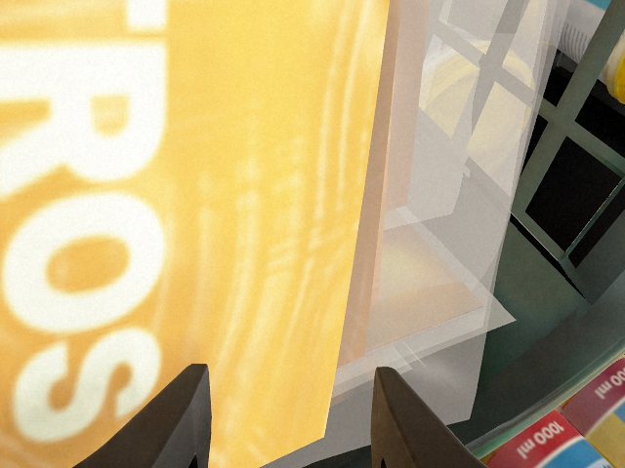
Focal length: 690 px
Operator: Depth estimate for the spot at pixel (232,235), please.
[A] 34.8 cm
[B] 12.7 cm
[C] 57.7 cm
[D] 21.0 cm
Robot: [B]
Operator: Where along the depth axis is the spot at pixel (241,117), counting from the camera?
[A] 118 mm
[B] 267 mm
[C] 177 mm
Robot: [A]
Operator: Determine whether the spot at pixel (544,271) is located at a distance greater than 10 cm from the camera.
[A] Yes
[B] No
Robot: [A]
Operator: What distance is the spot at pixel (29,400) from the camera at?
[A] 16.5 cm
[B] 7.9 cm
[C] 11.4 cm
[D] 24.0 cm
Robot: [C]
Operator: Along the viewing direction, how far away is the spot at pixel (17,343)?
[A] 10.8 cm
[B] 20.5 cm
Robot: [A]
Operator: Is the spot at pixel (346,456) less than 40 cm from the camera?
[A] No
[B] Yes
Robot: [B]
